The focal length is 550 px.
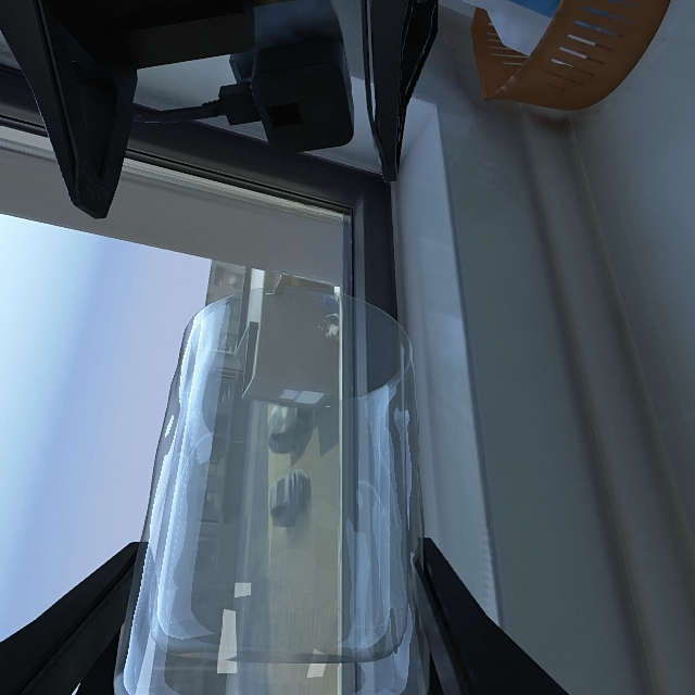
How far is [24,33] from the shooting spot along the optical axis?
0.541 feet

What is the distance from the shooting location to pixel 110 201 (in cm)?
18.9

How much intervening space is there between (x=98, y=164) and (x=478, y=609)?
0.580 ft

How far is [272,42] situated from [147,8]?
65mm

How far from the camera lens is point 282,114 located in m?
0.280

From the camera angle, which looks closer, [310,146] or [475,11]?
[310,146]

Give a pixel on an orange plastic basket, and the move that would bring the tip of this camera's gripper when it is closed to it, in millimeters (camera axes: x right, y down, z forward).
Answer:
(559, 83), offset (215, -303, 385)

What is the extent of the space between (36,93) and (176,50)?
70 mm

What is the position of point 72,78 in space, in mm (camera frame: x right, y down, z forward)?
(-86, -84, 172)

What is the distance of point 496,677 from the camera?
0.085 meters

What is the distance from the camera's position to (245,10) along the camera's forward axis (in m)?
0.205

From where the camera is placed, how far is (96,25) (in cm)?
19.7

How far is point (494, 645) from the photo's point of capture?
0.304ft

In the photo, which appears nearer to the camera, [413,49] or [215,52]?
[413,49]

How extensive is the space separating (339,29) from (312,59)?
2.3cm

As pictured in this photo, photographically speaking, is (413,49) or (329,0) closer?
(413,49)

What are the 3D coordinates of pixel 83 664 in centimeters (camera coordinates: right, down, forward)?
(-4.7, 5.6, 9.7)

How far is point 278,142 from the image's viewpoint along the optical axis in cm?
26.7
